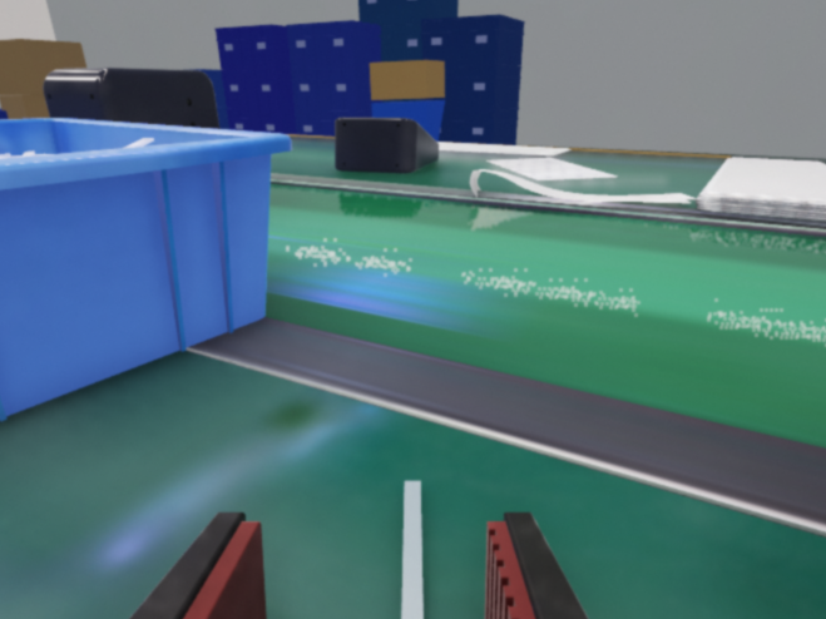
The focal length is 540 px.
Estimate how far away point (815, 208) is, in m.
0.40
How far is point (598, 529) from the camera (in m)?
0.13
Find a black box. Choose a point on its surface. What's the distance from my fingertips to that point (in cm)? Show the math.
Where the fingertips would meet: at (374, 581), depth ≈ 9.0 cm
Black box: at (392, 153), depth ≈ 68.7 cm
Forward = object depth − fingertip depth = 68.7 − 9.0 = 59.7 cm
Right of the fingertips ≈ -2.2 cm
Down from the fingertips ≈ -26.7 cm
Total distance = √(forward² + right² + down²) = √(59.7² + (-2.2)² + (-26.7)²) = 65.4 cm
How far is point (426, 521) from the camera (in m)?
0.13
